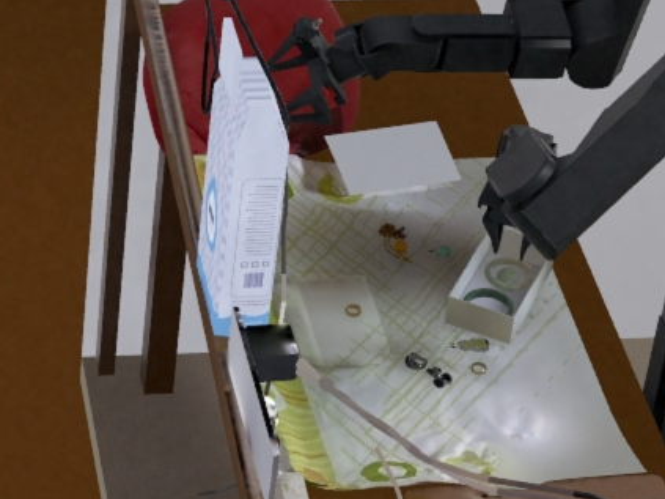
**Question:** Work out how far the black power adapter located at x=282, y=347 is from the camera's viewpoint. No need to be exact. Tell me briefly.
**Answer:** Roughly 372 cm.

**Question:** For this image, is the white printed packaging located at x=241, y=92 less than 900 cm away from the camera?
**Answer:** Yep

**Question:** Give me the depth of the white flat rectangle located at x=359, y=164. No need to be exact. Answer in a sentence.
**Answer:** The camera is 448 cm from the white flat rectangle located at x=359, y=164.

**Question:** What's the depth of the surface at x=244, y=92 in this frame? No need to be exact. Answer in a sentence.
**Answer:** The camera is 386 cm from the surface at x=244, y=92.

